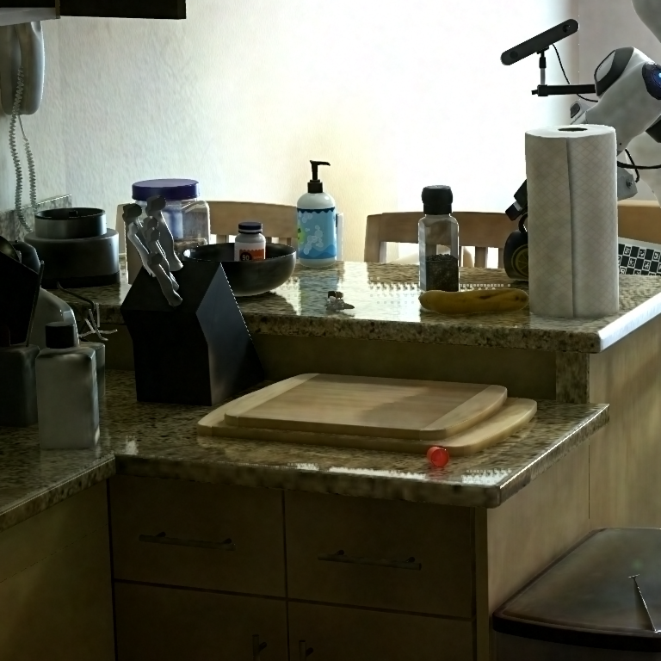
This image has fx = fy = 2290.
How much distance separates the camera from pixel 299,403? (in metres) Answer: 3.35 m from the camera.
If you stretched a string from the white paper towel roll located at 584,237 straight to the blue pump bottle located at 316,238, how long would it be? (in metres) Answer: approx 0.67 m
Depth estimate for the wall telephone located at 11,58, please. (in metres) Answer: The camera is 4.05 m from the wall telephone located at 11,58.
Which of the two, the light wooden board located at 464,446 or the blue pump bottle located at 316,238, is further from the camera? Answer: That's the blue pump bottle.
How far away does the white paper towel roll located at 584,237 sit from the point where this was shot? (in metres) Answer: 3.48 m from the camera.
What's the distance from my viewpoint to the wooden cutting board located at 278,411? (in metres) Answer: The wooden cutting board located at 278,411 sits about 3.30 m away.
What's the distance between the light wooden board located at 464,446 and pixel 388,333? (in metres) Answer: Best guess: 0.42 m.
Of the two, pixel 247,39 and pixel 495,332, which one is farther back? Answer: Pixel 247,39, I'd say.
